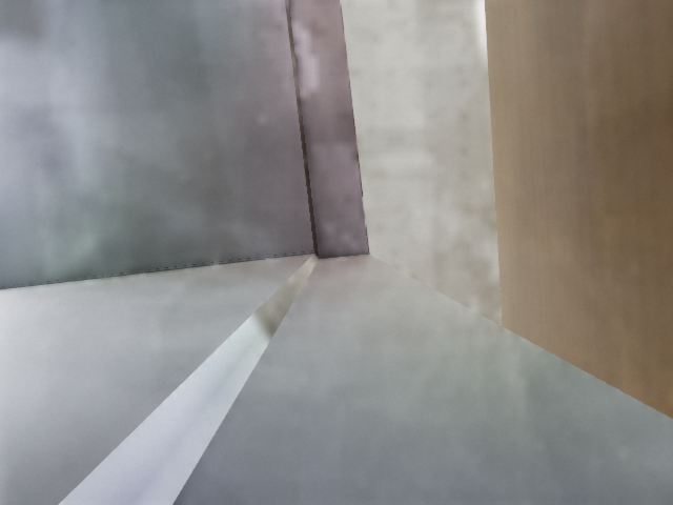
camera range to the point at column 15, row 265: 0.529 metres.
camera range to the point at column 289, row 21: 0.528 metres.
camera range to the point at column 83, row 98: 0.525 metres.
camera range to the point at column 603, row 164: 0.377 metres.
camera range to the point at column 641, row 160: 0.330 metres.
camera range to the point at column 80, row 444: 0.048 metres.
